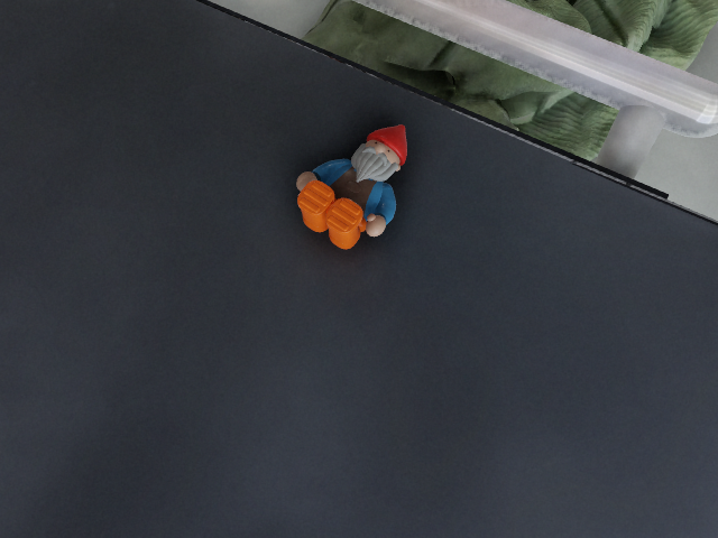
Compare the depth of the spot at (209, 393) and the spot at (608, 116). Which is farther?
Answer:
the spot at (608, 116)
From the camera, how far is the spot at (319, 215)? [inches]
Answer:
5.2 inches
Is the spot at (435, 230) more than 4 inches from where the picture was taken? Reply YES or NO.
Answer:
YES
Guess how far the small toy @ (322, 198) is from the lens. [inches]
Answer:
5.1 inches
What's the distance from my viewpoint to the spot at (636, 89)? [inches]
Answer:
6.1 inches
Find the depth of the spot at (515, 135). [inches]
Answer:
6.0 inches
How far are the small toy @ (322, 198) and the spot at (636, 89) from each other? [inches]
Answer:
3.7 inches
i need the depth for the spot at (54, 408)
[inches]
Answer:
5.2 inches
